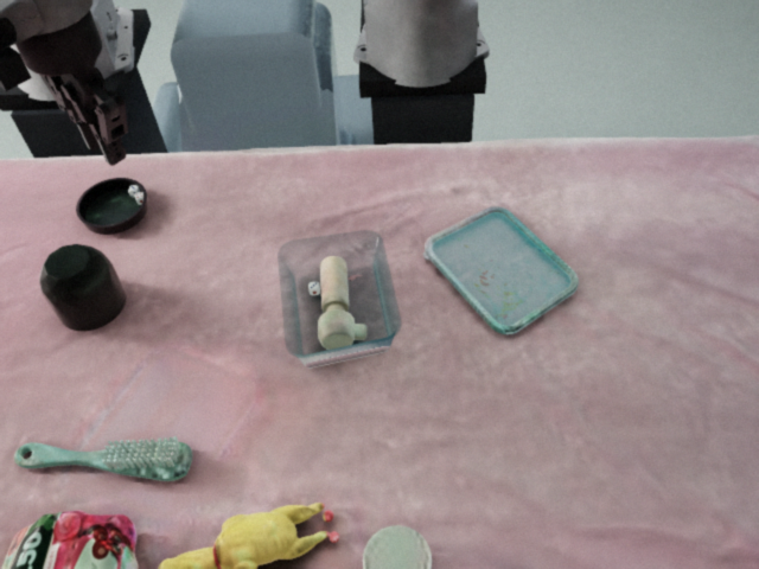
Operator: What is the Euclidean distance between the black dice shaker seen at column 87, row 286 and the yellow rubber chicken seen at column 248, row 548?
Robot: 12.5 inches
Operator: The teal plastic box lid and the green brush: which is further from the camera?
Robot: the teal plastic box lid
Operator: How far away from the viewer does the yellow rubber chicken sit?
Robot: 22.9 inches
